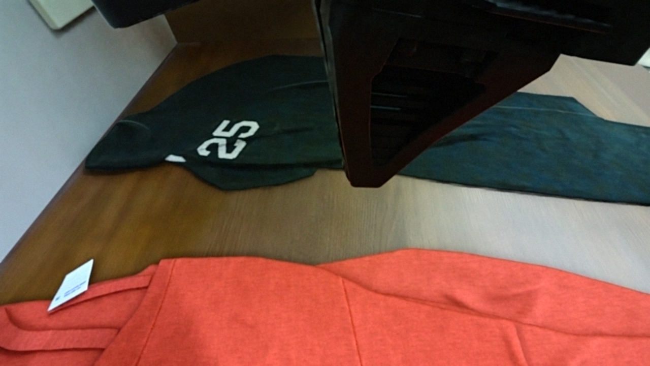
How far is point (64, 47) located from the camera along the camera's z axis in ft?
1.192

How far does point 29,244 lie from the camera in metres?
0.309

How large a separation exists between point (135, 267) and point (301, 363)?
191 mm

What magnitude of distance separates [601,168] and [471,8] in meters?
0.362

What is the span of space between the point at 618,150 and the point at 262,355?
431 millimetres

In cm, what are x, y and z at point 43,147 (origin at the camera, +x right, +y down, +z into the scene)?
(-33.4, -4.2, 33.9)

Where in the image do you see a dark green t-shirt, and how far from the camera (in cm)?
(270, 112), 41.8 cm

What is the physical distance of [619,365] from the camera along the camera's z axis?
0.658ft

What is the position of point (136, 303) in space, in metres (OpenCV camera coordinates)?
(-0.167, 0.106, 0.253)

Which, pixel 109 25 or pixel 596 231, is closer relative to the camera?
pixel 109 25

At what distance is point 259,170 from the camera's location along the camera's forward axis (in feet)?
1.140

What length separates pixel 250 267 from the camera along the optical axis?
10.28 inches

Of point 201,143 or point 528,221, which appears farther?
point 201,143

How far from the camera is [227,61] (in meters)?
0.533

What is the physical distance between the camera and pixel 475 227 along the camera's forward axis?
28.2 cm

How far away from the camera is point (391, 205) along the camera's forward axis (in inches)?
12.05

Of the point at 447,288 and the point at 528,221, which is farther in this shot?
the point at 528,221

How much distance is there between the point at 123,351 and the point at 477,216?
33.5 centimetres
